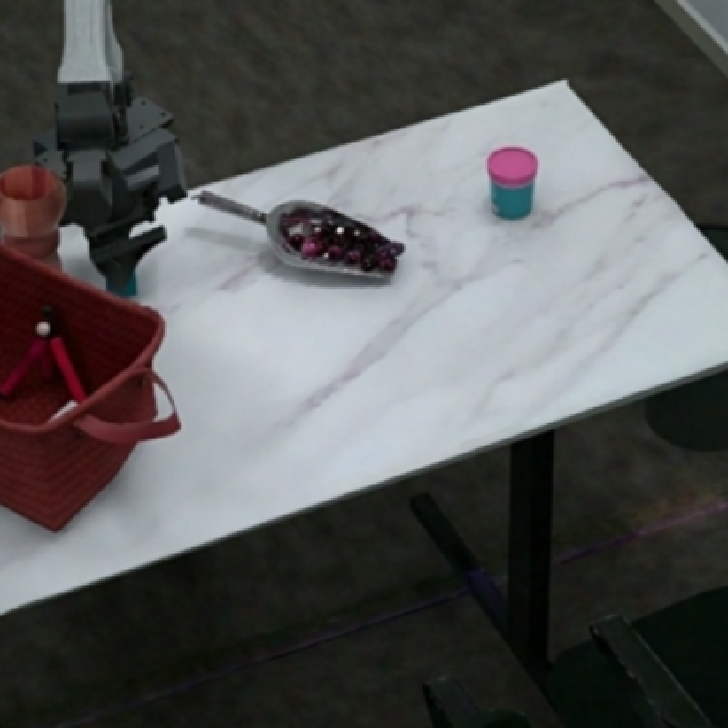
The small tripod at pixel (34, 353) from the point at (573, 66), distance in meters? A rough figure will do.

2.0 m

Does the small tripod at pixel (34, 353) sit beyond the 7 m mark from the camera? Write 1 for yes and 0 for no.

0

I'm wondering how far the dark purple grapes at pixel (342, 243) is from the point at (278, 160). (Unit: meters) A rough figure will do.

1.4 m

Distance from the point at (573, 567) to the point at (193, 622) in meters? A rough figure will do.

0.6 m

